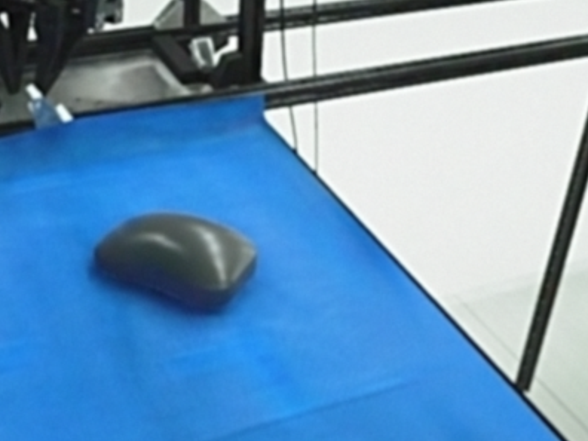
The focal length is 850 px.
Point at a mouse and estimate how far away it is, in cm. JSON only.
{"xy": [131, 253], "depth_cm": 54.0}
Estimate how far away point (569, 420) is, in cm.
140.6
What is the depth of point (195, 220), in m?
0.550
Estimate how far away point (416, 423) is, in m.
0.454
